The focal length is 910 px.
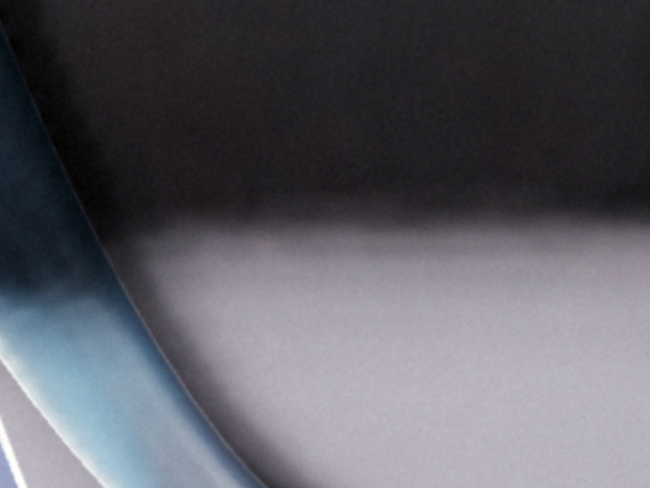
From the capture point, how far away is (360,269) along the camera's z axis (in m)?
0.081

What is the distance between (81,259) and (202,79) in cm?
1.7

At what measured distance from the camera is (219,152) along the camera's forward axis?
0.241ft

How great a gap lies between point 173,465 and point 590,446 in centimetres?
4.3

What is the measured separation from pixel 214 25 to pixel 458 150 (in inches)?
0.84

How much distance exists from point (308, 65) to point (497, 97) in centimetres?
1.5

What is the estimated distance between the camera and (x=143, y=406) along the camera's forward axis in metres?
0.082

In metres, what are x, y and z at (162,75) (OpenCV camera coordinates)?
(-0.012, -0.013, 0.069)

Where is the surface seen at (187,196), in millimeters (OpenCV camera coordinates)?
(-11, -4, 76)

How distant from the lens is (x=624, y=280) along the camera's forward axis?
0.263 ft

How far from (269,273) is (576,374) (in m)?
0.032

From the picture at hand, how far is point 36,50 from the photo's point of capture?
0.225 feet

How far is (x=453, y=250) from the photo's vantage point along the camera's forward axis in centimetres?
7.9

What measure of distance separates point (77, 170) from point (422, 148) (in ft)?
0.093

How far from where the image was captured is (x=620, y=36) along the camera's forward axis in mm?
65

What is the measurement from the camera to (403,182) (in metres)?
0.075

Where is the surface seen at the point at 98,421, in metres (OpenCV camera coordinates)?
(-0.020, 0.015, 0.082)

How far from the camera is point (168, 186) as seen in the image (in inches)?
2.98
